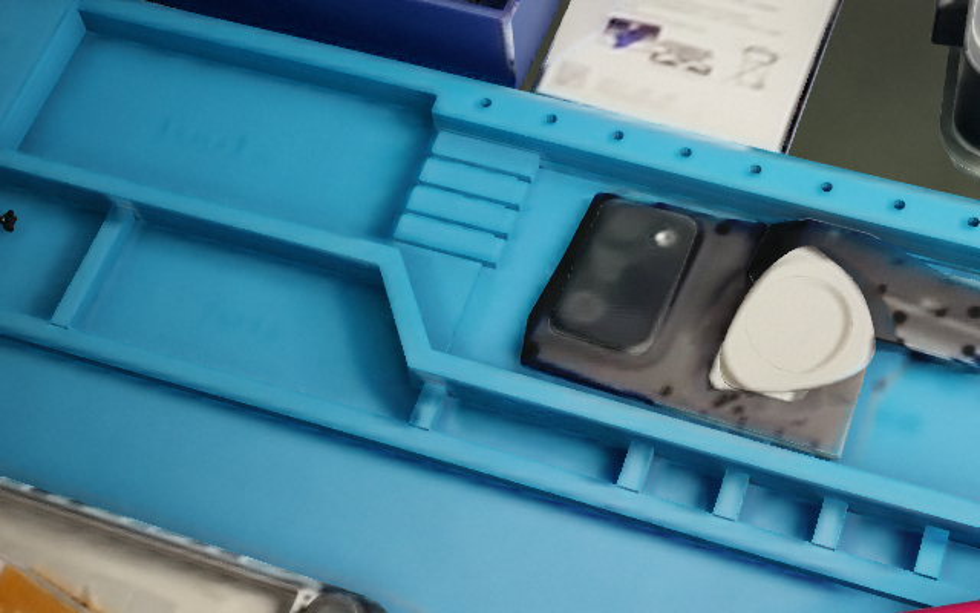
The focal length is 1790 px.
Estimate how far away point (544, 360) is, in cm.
36.4
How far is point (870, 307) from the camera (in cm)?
36.1
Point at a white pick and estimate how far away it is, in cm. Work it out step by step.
Position in the image: (824, 317)
Edges: (742, 391), (853, 280)
Span in the image = √((853 - 742)² + (391 - 280)²) = 157 px
Real span ≈ 3.2 cm
Depth = focal length · real span / span in the image = 1790 · 3.2 / 157 = 36.5 cm
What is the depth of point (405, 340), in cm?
36.3
